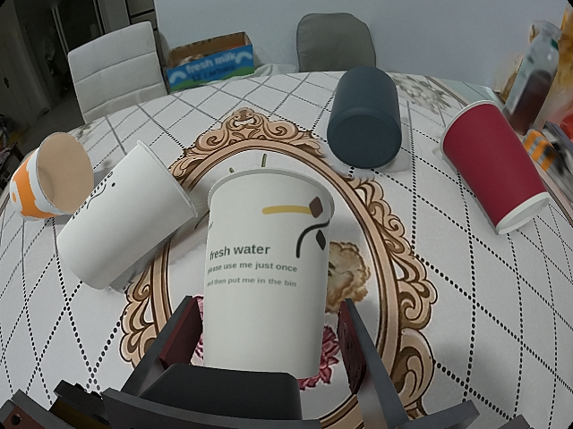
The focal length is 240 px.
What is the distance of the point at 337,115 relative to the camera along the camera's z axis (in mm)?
179

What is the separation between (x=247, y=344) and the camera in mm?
78

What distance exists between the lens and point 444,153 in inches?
8.57

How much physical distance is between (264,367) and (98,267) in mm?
117

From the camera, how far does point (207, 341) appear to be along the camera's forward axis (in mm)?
86

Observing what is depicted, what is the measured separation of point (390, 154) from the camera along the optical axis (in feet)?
0.62

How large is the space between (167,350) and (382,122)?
0.640ft

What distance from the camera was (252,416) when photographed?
22 mm

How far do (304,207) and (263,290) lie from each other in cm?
4.1

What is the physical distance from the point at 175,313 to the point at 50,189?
0.26m

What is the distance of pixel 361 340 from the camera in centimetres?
8.4

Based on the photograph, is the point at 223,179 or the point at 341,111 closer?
the point at 223,179

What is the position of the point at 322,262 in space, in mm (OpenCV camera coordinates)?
(16, 21, 107)

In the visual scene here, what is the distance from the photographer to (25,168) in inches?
5.03

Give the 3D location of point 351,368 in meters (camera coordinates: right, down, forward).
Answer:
(0.027, 0.063, 0.083)

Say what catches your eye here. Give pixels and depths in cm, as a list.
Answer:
- plastic bottle [530,94]: 24.2 cm
- dark teal cup [379,138]: 18.1 cm
- red paper cup [522,199]: 12.7 cm
- white paper cup [271,264]: 9.2 cm

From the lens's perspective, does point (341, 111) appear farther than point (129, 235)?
Yes

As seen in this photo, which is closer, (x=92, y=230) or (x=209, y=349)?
(x=209, y=349)
